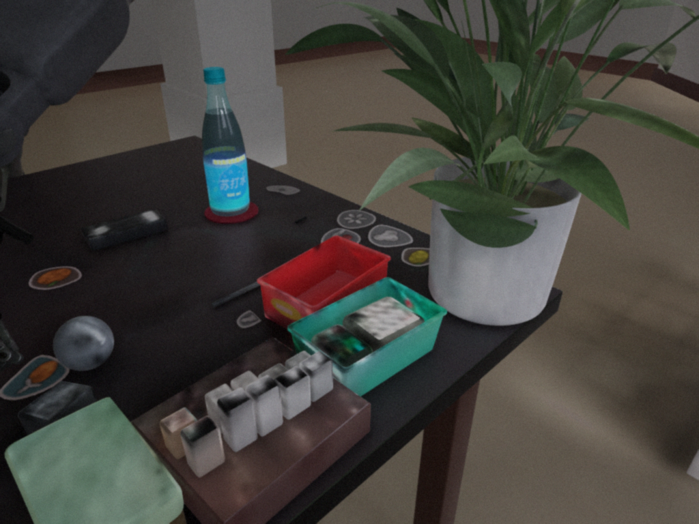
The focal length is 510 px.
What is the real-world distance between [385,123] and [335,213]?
1.001ft

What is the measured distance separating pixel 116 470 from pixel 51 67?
1.278 ft

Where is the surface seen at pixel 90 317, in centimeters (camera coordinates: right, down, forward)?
(-26.8, 5.8, 53.0)

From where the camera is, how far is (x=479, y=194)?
51.6 centimetres

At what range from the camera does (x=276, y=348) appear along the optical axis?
51.3 centimetres

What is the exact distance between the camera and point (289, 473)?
391 mm

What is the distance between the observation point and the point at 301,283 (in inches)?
25.72

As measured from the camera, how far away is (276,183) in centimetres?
98.2

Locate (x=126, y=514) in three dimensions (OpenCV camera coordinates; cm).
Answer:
(-15.4, 17.5, 35.4)

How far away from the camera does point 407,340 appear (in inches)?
20.20

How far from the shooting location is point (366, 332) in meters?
0.523

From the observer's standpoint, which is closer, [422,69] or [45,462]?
[45,462]

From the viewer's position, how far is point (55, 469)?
386mm

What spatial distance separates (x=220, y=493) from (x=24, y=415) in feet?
0.664

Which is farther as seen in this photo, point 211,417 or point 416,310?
point 416,310

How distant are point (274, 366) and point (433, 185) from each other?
232mm

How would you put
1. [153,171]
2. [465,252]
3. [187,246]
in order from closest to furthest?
[465,252]
[187,246]
[153,171]
